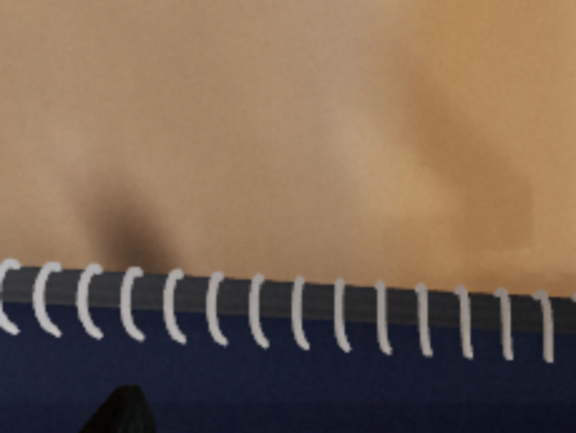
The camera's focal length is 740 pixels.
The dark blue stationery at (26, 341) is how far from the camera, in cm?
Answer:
15.9
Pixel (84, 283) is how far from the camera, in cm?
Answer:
15.2
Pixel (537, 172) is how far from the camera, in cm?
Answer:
13.4
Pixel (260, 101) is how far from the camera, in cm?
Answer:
13.5
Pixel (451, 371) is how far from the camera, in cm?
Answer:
15.0
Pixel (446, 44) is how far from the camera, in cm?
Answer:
12.3
